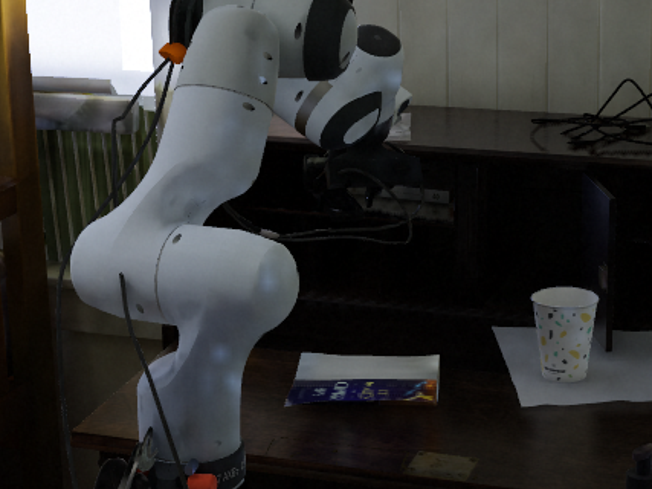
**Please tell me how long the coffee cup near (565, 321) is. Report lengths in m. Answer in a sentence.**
I make the coffee cup near (565, 321) about 0.13 meters.

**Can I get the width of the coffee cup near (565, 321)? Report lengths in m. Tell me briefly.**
The coffee cup near (565, 321): about 0.07 meters.

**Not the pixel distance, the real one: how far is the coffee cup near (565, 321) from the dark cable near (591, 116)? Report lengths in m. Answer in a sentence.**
I'd say 0.44 meters.

